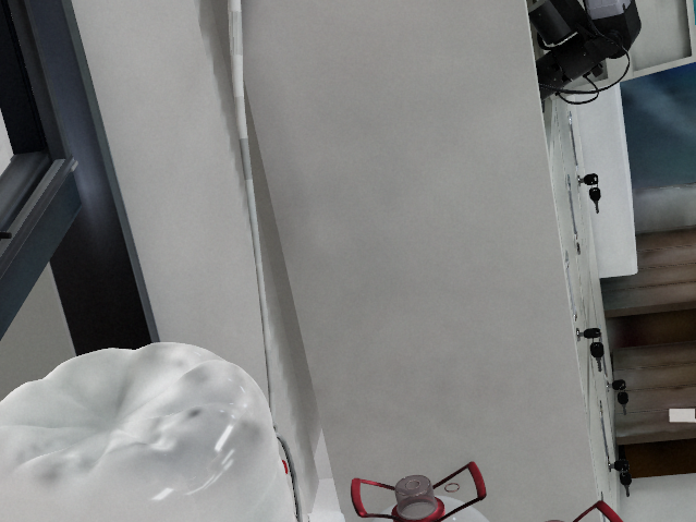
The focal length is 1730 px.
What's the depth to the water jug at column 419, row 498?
about 2.64 m
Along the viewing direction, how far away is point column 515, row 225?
about 2.58 m
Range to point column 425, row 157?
about 2.55 m
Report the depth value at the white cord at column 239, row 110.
about 2.45 m
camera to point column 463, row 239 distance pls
about 2.60 m
